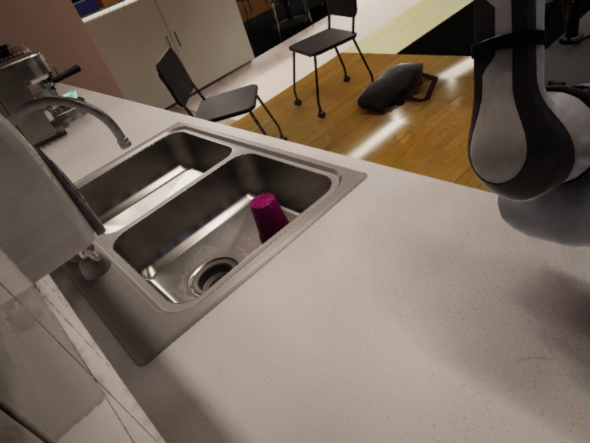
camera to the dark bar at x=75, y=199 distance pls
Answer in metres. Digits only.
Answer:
0.567
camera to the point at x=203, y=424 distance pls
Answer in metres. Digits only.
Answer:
0.557
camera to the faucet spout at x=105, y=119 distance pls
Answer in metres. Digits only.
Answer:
0.826
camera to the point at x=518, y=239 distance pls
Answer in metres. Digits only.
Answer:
0.649
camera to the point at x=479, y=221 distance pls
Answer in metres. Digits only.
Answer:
0.702
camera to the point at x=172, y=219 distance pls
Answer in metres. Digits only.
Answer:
1.080
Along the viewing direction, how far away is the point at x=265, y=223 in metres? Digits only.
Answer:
0.949
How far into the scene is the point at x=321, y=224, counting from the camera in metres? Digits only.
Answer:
0.813
